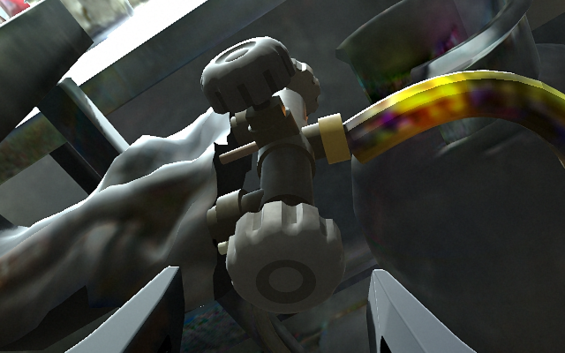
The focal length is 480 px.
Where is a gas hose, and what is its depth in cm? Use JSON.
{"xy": [439, 106], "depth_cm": 15.2}
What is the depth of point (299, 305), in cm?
11.5
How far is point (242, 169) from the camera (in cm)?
18.1
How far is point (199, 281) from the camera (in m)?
0.125
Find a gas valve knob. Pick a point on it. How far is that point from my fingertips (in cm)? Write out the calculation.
Where the fingertips would meet: pixel (276, 288), depth ≈ 11.1 cm
Gas valve knob: pixel (272, 248), depth ≈ 10.6 cm
Ahead = object depth − fingertip depth = 10.6 − 11.1 = -0.5 cm
Right of the fingertips ≈ -0.1 cm
Down from the fingertips ≈ -1.0 cm
Distance = √(ahead² + right² + down²) = √((-0.5)² + (-0.1)² + (-1.0)²) = 1.1 cm
